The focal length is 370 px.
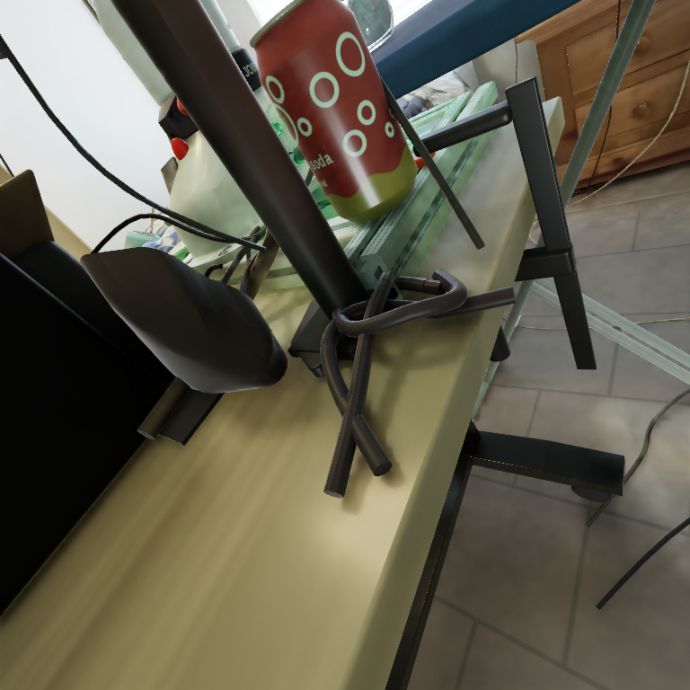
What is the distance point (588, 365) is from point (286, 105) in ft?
1.159

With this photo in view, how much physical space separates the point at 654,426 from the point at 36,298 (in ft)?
3.624

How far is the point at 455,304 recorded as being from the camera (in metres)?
0.180

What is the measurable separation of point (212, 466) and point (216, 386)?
57mm

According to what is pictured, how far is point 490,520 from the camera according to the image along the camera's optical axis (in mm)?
878

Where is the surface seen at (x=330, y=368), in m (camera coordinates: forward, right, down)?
(0.193, -0.008, 0.012)

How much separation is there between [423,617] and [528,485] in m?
0.398

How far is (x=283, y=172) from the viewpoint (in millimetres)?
187

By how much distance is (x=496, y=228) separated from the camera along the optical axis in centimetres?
24.4

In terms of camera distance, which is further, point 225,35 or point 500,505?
point 500,505

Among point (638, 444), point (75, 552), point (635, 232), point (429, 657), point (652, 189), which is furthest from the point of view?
point (652, 189)

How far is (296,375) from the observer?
24.2cm

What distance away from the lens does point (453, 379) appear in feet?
0.572

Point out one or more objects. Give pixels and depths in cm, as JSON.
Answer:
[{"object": "red soda can", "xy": [358, 159], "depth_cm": 22.5}]

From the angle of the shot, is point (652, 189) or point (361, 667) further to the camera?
point (652, 189)

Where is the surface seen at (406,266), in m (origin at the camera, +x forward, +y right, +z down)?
(0.242, 0.040, -0.051)

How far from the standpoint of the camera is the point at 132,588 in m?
0.185

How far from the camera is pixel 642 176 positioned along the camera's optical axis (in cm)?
145.7
